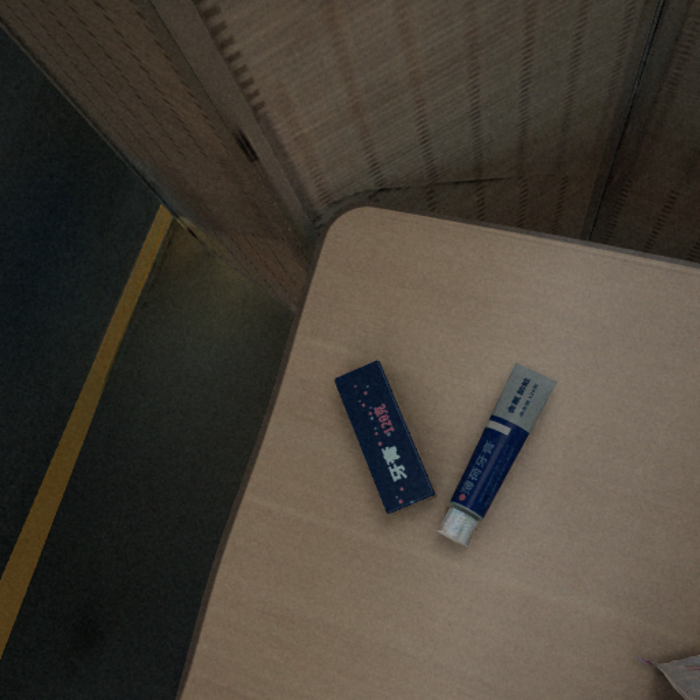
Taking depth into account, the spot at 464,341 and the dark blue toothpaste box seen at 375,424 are 13.3 cm apart.
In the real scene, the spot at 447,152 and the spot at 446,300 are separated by 20.4 cm, point to point.
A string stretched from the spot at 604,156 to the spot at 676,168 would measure 10.2 cm.
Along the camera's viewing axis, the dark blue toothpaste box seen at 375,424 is 72.9 cm out.
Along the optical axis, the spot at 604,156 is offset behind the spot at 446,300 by 33.6 cm.
